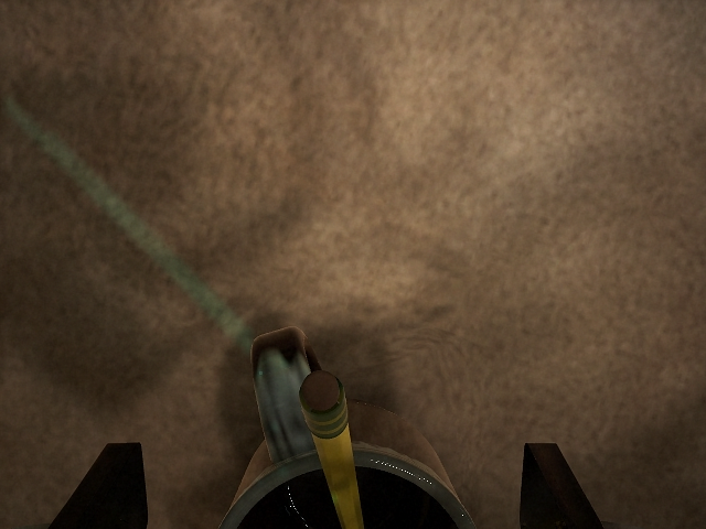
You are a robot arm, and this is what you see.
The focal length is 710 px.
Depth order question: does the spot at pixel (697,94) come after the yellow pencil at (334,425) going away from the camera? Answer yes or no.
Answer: yes
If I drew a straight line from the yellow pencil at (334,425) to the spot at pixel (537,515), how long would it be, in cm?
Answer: ~4.9cm
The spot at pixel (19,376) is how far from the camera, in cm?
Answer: ~26.8cm
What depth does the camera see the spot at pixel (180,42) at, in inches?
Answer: ~10.2in
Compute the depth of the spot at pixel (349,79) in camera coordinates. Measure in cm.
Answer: ~26.3cm
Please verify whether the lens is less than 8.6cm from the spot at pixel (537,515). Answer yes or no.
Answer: no
